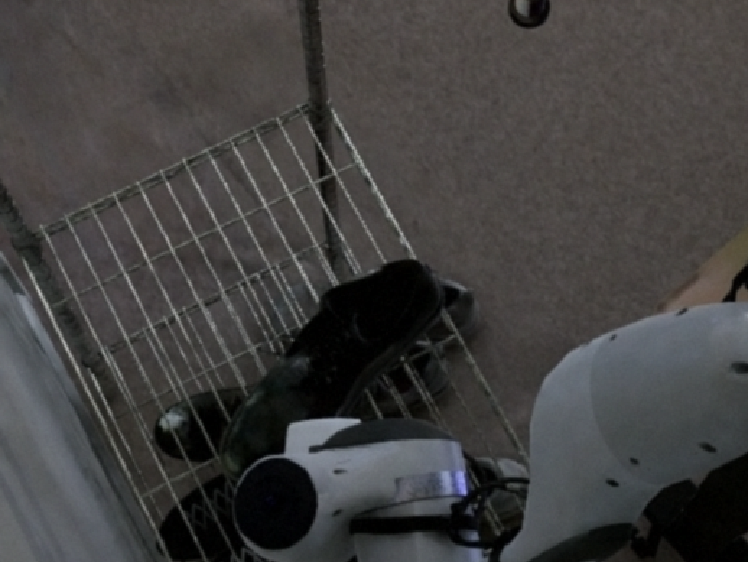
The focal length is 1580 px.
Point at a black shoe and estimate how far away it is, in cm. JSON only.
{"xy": [376, 330], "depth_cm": 176.1}
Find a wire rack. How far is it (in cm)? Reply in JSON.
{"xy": [334, 243], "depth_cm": 226.3}
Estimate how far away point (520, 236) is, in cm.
246.7
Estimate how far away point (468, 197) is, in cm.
248.4
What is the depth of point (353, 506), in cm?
118.6
